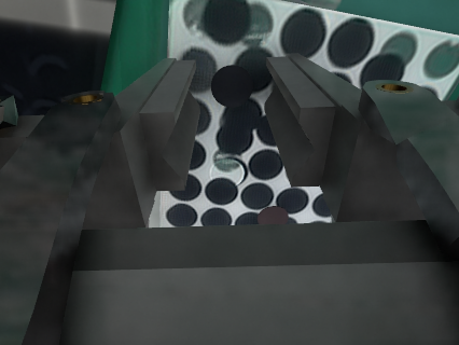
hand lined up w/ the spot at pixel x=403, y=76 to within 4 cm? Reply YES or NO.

NO.

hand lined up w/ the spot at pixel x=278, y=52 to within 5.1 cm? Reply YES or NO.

YES.

